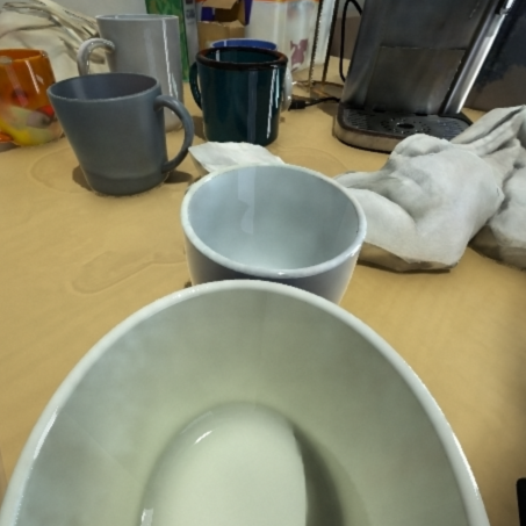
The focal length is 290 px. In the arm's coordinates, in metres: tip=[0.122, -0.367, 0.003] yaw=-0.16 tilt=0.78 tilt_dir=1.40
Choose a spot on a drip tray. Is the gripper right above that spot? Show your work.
Drip tray: pixel (438, 130)
Going straight down, the gripper lands at: (240, 522)
Error right in the picture ≈ 0.238 m
Error up in the picture ≈ 0.339 m
Picture right, in the arm's axes = (cos(yaw), sin(yaw)) = (cos(-0.16), sin(-0.16)) = (0.987, -0.159)
Picture up, in the arm's axes = (-sin(yaw), cos(yaw)) = (0.159, 0.987)
Move = error right × picture right + error up × picture up = 0.238 × (0.987, -0.159) + 0.339 × (0.159, 0.987) = (0.289, 0.297) m
New position = tip + move = (0.122, -0.367) + (0.289, 0.297) = (0.411, -0.070) m
Length of the move = √(0.289² + 0.297²) = 0.414 m
Lined up (within 0.02 m)? 0.414 ≥ 0.02, so no
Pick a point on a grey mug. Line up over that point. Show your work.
Grey mug: pixel (131, 112)
Going straight down, the gripper lands at: (240, 522)
Error right in the picture ≈ -0.086 m
Error up in the picture ≈ 0.222 m
Picture right, in the arm's axes = (cos(yaw), sin(yaw)) = (cos(-0.16), sin(-0.16)) = (0.987, -0.159)
Picture up, in the arm's axes = (-sin(yaw), cos(yaw)) = (0.159, 0.987)
Move = error right × picture right + error up × picture up = -0.086 × (0.987, -0.159) + 0.222 × (0.159, 0.987) = (-0.050, 0.233) m
New position = tip + move = (0.122, -0.367) + (-0.050, 0.233) = (0.072, -0.134) m
Length of the move = √((-0.050)² + 0.233²) = 0.238 m
Already lined up (within 0.02 m)? 0.238 ≥ 0.02, so no
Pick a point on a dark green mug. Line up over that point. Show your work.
Dark green mug: pixel (228, 84)
Going straight down, the gripper lands at: (240, 522)
Error right in the picture ≈ -0.016 m
Error up in the picture ≈ 0.318 m
Picture right, in the arm's axes = (cos(yaw), sin(yaw)) = (cos(-0.16), sin(-0.16)) = (0.987, -0.159)
Picture up, in the arm's axes = (-sin(yaw), cos(yaw)) = (0.159, 0.987)
Move = error right × picture right + error up × picture up = -0.016 × (0.987, -0.159) + 0.318 × (0.159, 0.987) = (0.035, 0.316) m
New position = tip + move = (0.122, -0.367) + (0.035, 0.316) = (0.157, -0.051) m
Length of the move = √(0.035² + 0.316²) = 0.318 m
Already lined up (within 0.02 m)? 0.318 ≥ 0.02, so no
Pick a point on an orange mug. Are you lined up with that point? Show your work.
Orange mug: pixel (27, 72)
Going straight down, the gripper lands at: (240, 522)
Error right in the picture ≈ -0.224 m
Error up in the picture ≈ 0.327 m
Picture right, in the arm's axes = (cos(yaw), sin(yaw)) = (cos(-0.16), sin(-0.16)) = (0.987, -0.159)
Picture up, in the arm's axes = (-sin(yaw), cos(yaw)) = (0.159, 0.987)
Move = error right × picture right + error up × picture up = -0.224 × (0.987, -0.159) + 0.327 × (0.159, 0.987) = (-0.169, 0.358) m
New position = tip + move = (0.122, -0.367) + (-0.169, 0.358) = (-0.047, -0.009) m
Length of the move = √((-0.169)² + 0.358²) = 0.396 m
Lined up (within 0.02 m)? 0.396 ≥ 0.02, so no
